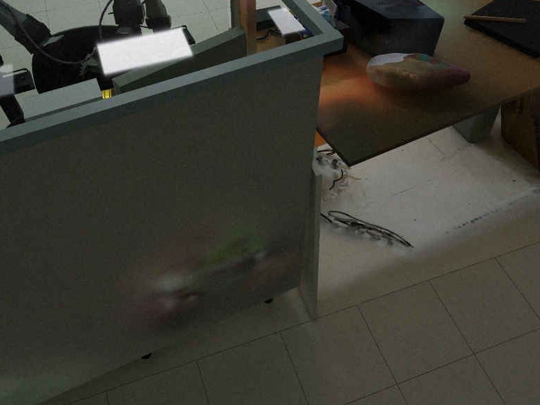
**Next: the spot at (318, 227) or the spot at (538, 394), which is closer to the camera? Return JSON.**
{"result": "spot at (318, 227)"}

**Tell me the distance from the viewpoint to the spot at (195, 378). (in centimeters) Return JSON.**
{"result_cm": 157}

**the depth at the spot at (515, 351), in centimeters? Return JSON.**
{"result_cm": 164}

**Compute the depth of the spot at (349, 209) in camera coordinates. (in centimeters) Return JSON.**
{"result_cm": 200}

